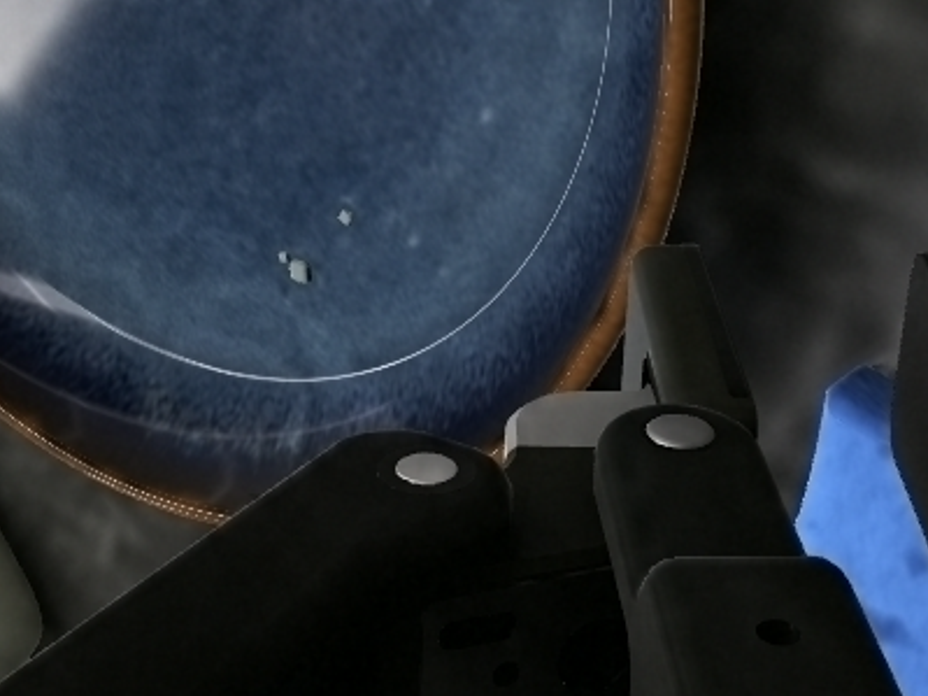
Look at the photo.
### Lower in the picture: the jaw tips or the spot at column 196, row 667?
the spot at column 196, row 667

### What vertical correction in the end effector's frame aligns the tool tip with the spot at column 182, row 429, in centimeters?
down: 8.0

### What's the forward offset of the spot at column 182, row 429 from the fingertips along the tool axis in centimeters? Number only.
13.1

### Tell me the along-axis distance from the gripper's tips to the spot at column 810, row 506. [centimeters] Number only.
5.4

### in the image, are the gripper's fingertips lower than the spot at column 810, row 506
no

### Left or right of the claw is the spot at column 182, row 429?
left

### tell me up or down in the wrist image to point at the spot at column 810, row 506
down

